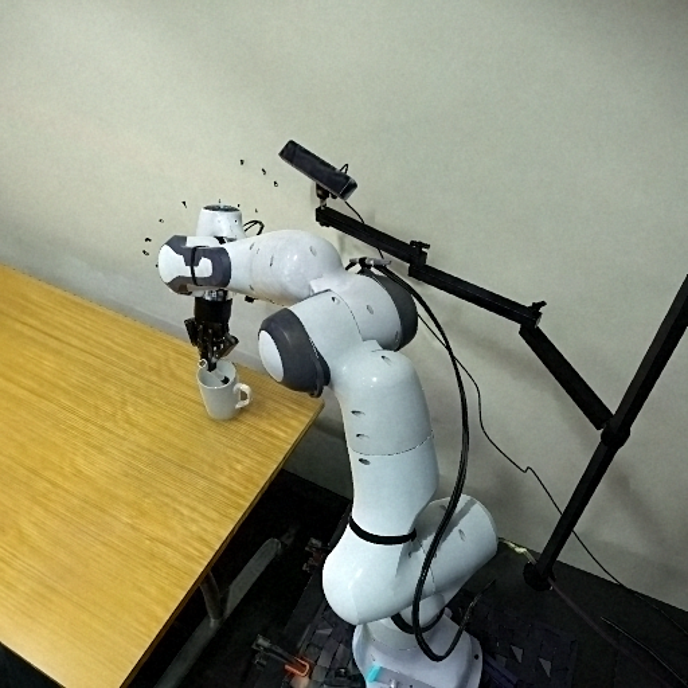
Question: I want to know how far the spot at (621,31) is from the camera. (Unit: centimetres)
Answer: 86.9

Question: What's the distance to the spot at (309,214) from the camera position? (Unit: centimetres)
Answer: 135.3

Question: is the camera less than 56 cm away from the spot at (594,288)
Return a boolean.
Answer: False

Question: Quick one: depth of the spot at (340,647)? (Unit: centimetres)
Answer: 110.2

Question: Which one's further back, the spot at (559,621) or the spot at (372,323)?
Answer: spot at (559,621)

